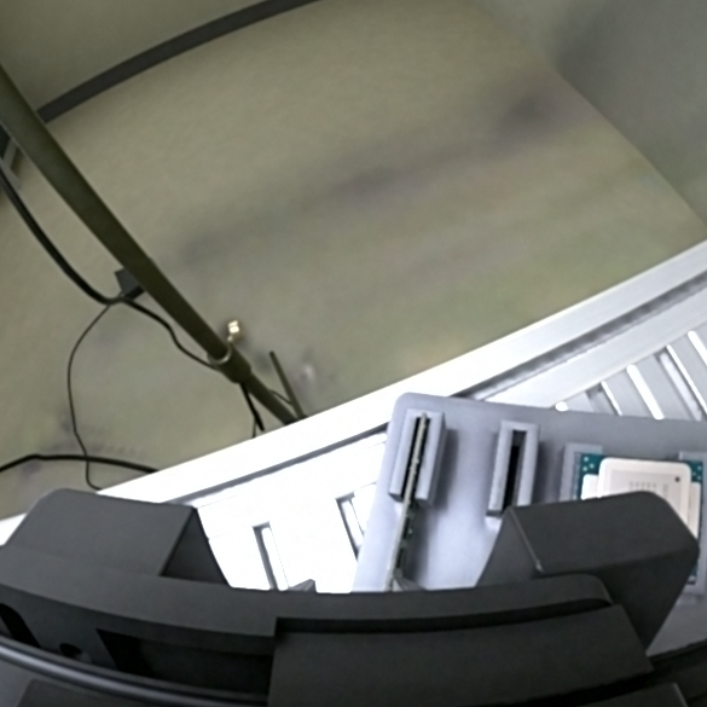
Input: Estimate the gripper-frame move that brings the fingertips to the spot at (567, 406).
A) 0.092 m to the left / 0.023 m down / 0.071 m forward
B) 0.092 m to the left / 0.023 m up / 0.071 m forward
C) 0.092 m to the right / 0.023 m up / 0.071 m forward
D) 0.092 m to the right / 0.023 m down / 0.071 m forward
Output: C
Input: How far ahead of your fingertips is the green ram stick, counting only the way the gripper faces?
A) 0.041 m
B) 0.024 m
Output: A
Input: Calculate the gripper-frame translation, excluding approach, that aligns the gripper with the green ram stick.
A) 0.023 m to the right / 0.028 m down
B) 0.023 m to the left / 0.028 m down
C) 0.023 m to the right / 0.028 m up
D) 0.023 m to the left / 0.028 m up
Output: C
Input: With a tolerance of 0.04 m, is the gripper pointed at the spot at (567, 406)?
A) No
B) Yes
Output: A
